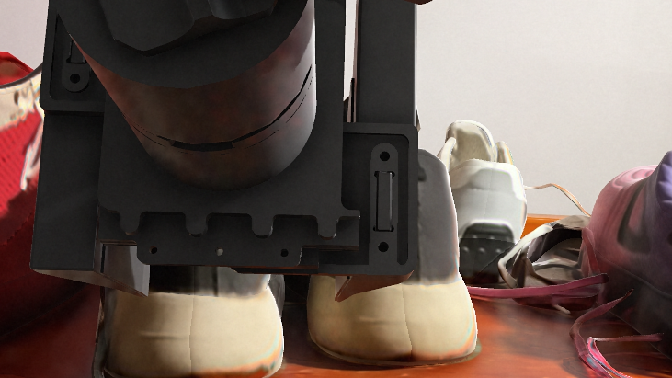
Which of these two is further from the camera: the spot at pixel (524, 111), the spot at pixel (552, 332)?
The spot at pixel (524, 111)
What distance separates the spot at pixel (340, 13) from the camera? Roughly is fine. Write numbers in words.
Thirty-three centimetres
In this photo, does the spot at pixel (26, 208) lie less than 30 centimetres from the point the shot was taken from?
No
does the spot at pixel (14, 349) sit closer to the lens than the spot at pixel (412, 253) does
No
